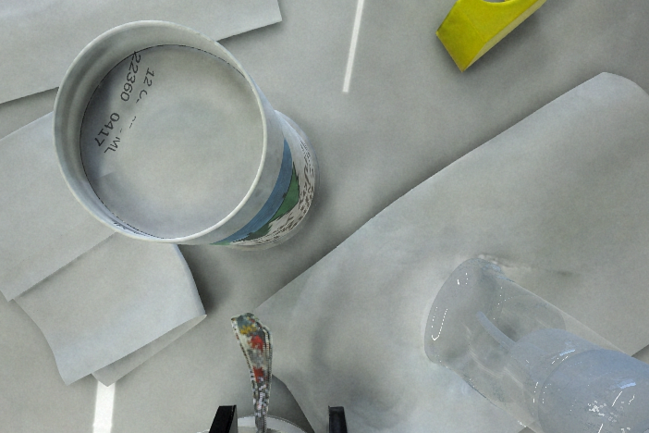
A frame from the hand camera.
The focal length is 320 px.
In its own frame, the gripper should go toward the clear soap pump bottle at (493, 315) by 102 mm to the right and 33 mm up.
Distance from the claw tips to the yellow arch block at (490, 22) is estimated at 234 mm.
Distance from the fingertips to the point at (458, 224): 158 mm.
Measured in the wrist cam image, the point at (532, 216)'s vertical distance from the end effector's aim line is 74 mm up.
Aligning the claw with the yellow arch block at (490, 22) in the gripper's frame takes 112 mm to the right and 182 mm up.
